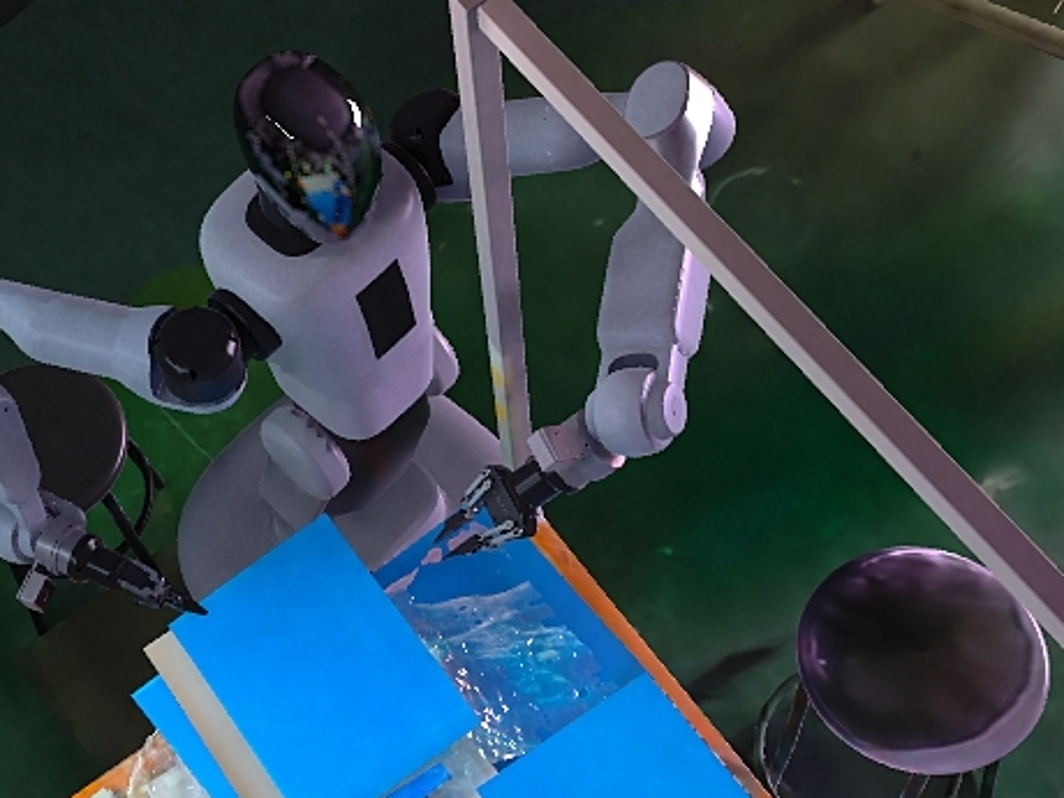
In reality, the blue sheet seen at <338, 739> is 0.8 feet wide.
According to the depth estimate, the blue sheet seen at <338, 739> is 7.8 feet from the camera.
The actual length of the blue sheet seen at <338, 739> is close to 1.2 feet.
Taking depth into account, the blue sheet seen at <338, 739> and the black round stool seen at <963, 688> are 2.7 feet apart.
